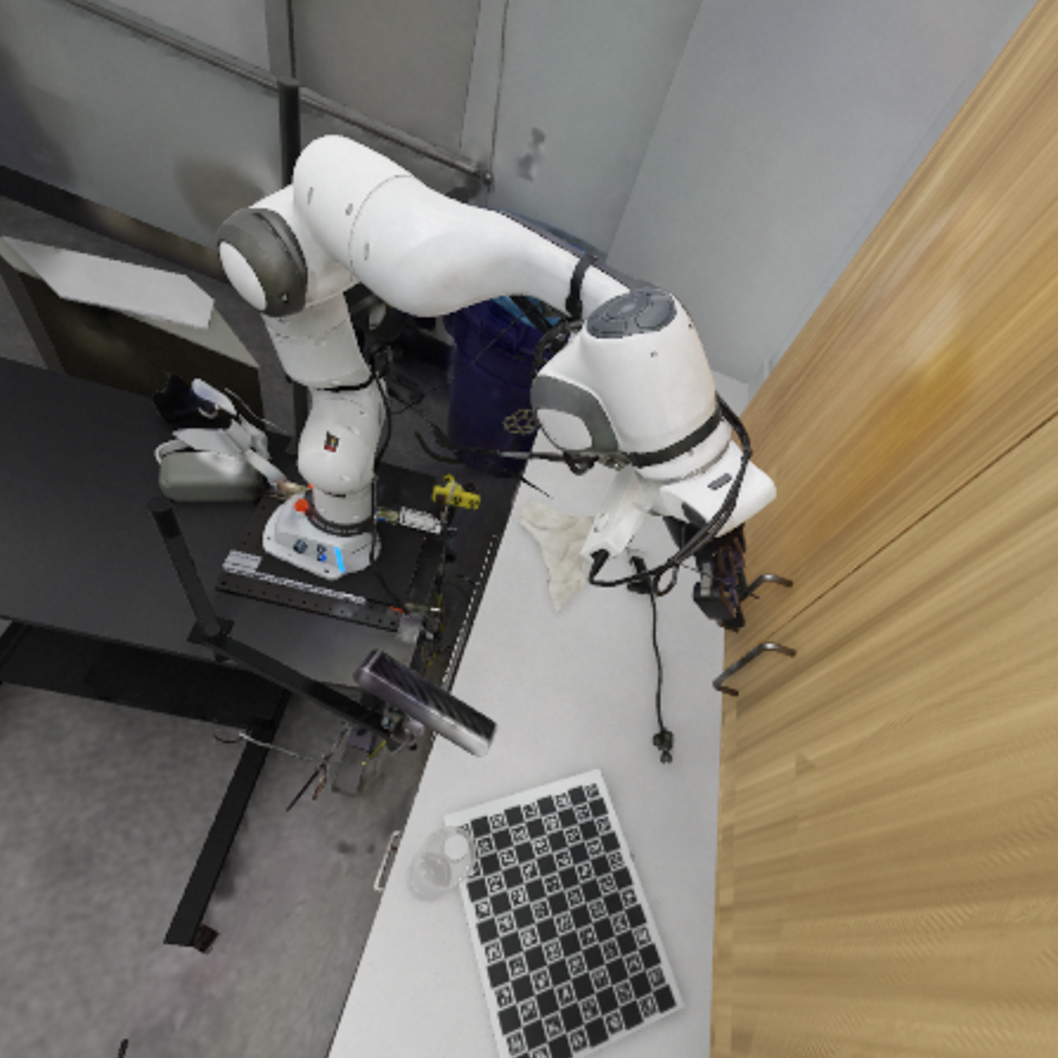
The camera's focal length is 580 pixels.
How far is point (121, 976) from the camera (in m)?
1.40
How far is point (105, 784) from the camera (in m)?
1.59
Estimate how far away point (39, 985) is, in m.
1.35
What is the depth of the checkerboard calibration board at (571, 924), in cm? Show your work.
True size ≈ 29.6 cm
Endpoints: (475, 954), (648, 901)
Size in pixels = √((648 − 475)² + (954 − 901)²) = 181 px
Distance from the camera = focal length × true size ÷ size in pixels = 580 × 29.6 ÷ 181 = 94.9 cm
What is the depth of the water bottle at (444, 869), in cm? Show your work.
True size ≈ 6.5 cm
Endpoints: (421, 846), (458, 883)
Size in pixels = √((458 − 421)² + (883 − 846)²) = 52 px
Distance from the camera = focal length × true size ÷ size in pixels = 580 × 6.5 ÷ 52 = 72.5 cm
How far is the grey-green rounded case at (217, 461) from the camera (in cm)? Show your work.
True size ≈ 15.5 cm
Endpoints: (210, 428), (227, 501)
Size in pixels = √((227 − 210)² + (501 − 428)²) = 75 px
Distance from the camera = focal length × true size ÷ size in pixels = 580 × 15.5 ÷ 75 = 119.9 cm
